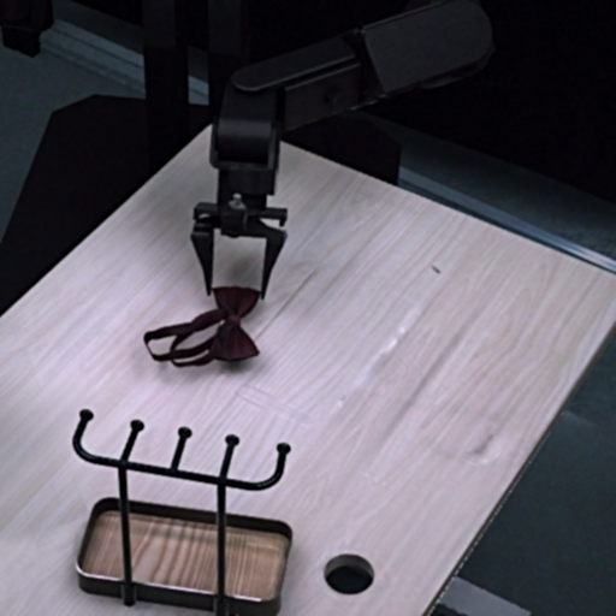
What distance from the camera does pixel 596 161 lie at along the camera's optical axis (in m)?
2.789

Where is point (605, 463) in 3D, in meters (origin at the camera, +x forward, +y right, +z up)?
(2.558, 0.475, -0.248)

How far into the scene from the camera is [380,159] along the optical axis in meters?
2.694

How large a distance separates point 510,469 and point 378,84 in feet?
1.541

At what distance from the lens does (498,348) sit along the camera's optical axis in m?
1.806

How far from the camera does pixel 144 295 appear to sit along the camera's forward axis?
1.853 m

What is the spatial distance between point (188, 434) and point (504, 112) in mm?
1527

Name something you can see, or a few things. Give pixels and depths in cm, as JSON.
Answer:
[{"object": "black hook rack", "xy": [131, 561], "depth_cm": 156.8}, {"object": "dark red bow tie", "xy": [230, 342], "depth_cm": 176.2}]

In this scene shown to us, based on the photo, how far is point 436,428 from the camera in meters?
1.716

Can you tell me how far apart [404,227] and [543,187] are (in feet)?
3.806

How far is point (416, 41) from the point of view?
1847 millimetres

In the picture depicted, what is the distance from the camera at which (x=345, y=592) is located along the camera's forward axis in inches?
93.06

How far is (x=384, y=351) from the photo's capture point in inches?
70.75

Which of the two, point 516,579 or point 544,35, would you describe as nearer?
point 516,579

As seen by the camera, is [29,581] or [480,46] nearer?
[29,581]

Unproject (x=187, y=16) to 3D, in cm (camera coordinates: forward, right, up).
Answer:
(309.6, -23.3, 56.3)

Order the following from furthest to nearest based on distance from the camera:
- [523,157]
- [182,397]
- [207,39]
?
[207,39]
[523,157]
[182,397]

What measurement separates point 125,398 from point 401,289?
14.02 inches
